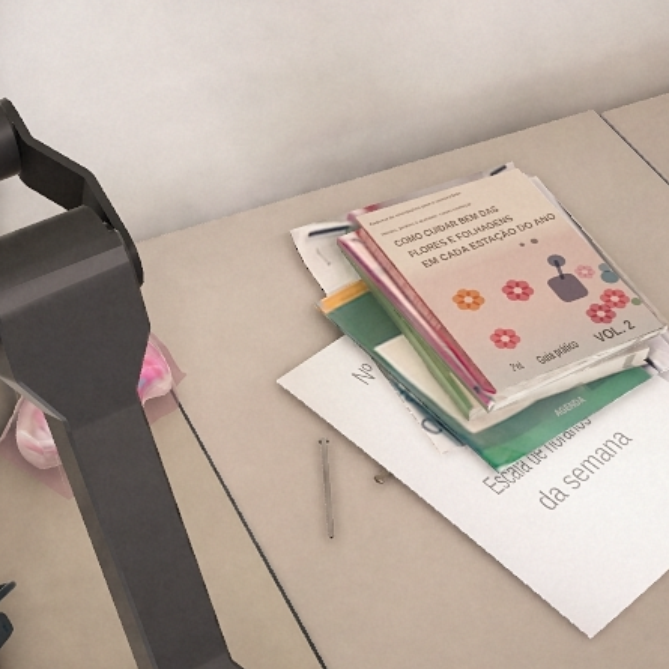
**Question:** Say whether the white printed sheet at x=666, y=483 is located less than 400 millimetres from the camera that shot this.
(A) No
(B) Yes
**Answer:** A

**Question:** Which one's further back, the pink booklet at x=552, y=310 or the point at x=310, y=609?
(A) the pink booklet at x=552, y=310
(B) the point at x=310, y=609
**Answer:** A

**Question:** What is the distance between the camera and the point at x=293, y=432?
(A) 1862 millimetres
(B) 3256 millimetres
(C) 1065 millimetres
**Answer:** C

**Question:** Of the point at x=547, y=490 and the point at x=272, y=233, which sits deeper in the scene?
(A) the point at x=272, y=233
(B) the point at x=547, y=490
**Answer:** A

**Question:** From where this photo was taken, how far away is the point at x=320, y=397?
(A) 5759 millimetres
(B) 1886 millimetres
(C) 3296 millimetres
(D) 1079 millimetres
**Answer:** D

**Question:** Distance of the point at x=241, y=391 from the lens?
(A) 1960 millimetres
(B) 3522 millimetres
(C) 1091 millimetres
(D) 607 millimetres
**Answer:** C

